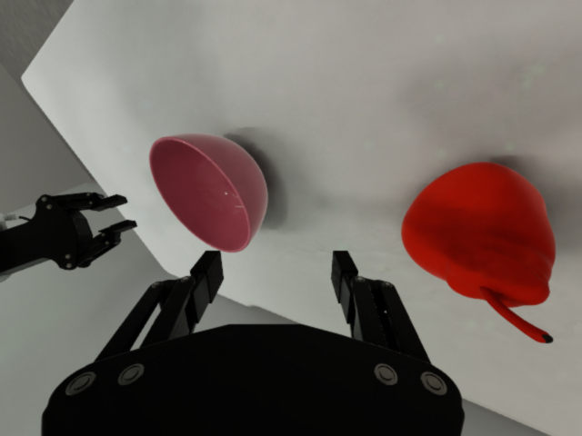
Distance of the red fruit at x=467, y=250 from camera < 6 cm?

No.

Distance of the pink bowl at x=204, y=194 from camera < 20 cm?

No.

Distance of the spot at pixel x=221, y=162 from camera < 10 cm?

No.

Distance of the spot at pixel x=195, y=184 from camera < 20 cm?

No.

